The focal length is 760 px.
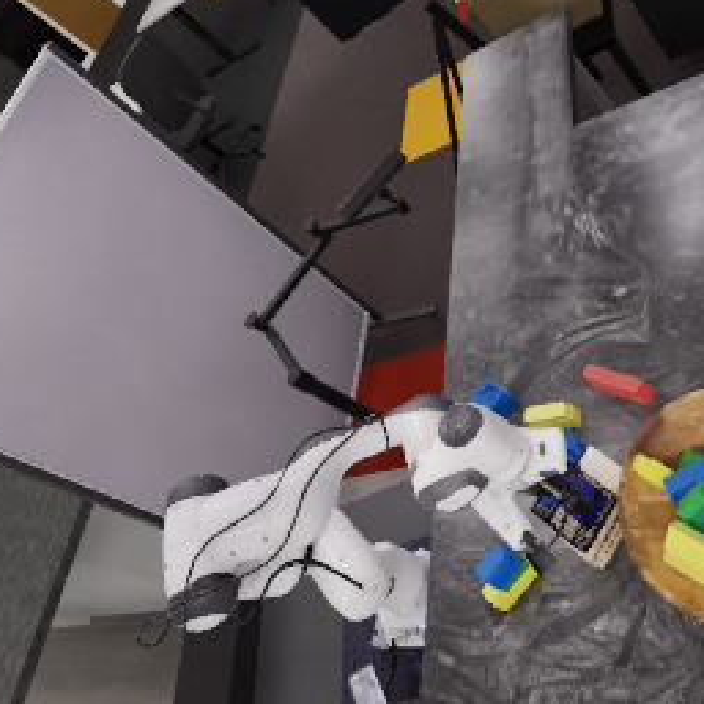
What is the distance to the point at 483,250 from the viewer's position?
1911 millimetres

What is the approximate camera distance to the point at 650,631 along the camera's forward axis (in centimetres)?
131.9

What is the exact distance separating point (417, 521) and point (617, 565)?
64.9 centimetres

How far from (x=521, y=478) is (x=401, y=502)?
2.741ft

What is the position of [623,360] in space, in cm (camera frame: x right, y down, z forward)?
(55.8, 0.3, 152.0)

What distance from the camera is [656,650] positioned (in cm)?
130.4

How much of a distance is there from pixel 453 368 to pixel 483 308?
160 millimetres

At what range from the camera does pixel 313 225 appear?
1.679 m

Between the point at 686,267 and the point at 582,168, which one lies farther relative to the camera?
the point at 582,168

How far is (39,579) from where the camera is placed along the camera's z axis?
8.748ft

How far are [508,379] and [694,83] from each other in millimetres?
831

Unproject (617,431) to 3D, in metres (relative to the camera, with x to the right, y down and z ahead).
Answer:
(0.520, 0.135, 1.476)

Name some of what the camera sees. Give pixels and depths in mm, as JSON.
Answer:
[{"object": "wooden bowl", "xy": [675, 434], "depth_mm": 1339}]

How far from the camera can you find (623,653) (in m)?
1.340

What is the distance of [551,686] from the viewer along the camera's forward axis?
4.619 feet

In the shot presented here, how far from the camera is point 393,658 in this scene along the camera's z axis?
181.2 centimetres
